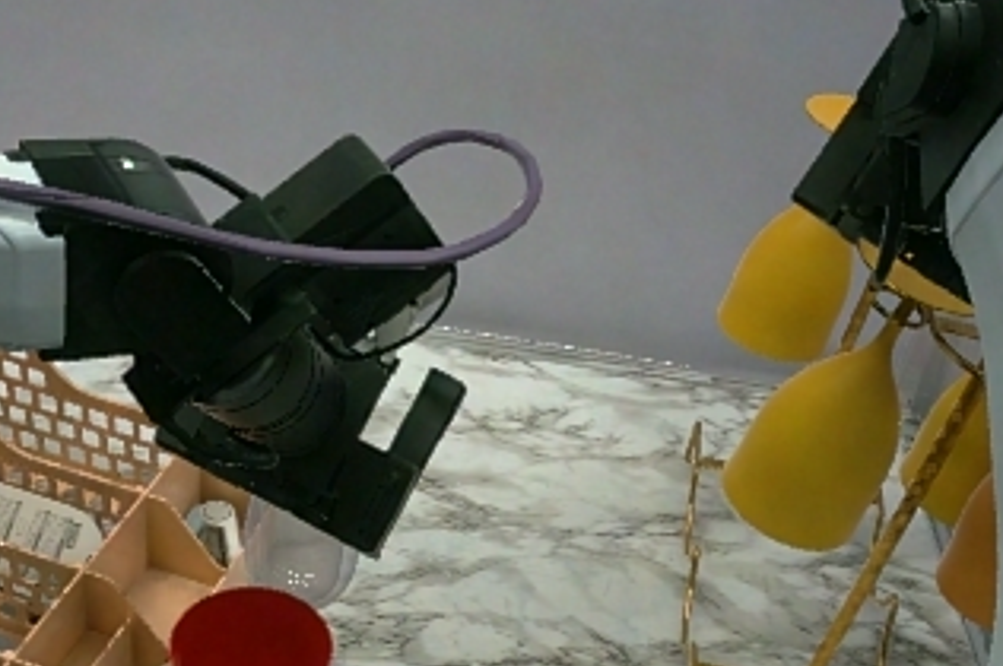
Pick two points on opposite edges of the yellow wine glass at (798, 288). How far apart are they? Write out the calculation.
Real span ≈ 8.0 cm
Edge pixels: (740, 262), (844, 310)
Span in pixels = √((844 − 740)² + (310 − 262)²) = 115 px
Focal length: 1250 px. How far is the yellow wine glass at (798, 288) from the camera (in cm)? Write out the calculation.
Distance from the camera = focal length × real span / span in pixels = 1250 × 8.0 / 115 = 87.0 cm
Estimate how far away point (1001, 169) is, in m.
0.351
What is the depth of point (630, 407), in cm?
113.4
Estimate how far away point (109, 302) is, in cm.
45.8
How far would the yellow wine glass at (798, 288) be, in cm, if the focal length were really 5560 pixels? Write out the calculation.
Distance from the camera = focal length × real span / span in pixels = 5560 × 8.0 / 115 = 386.8 cm
